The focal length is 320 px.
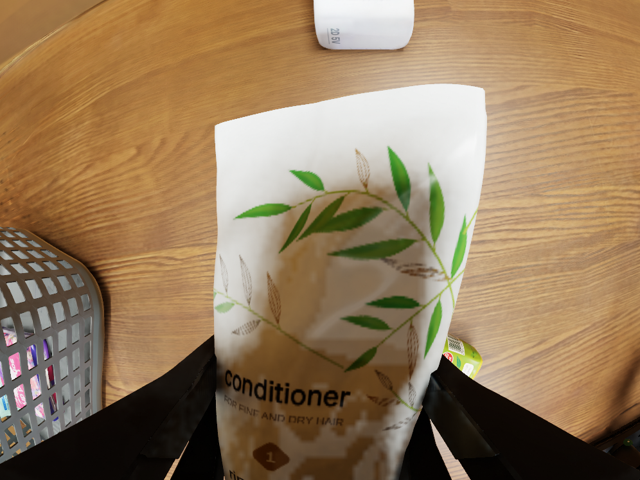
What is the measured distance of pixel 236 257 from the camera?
0.074m

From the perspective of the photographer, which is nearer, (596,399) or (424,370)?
(424,370)

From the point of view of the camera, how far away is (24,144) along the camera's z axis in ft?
1.102

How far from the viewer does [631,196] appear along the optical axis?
0.270 meters

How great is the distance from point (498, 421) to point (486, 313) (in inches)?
11.66

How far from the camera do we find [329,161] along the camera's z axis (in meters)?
0.069

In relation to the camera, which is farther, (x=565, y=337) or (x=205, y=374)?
(x=565, y=337)

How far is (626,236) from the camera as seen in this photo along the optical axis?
10.82 inches

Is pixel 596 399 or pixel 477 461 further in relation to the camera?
pixel 596 399

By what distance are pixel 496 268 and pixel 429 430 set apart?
0.266 m

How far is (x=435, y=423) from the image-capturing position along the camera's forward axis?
57 millimetres

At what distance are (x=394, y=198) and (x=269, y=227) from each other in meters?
0.029

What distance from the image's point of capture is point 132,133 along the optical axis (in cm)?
31.7

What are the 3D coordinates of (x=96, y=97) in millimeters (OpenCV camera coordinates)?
(-286, -182, 318)

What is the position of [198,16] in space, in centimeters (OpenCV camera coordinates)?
(-14.1, -26.2, 29.9)

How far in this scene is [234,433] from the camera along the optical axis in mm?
65

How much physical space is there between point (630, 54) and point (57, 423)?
1.026 metres

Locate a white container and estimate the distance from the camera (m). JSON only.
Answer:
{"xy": [319, 320], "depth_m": 0.061}
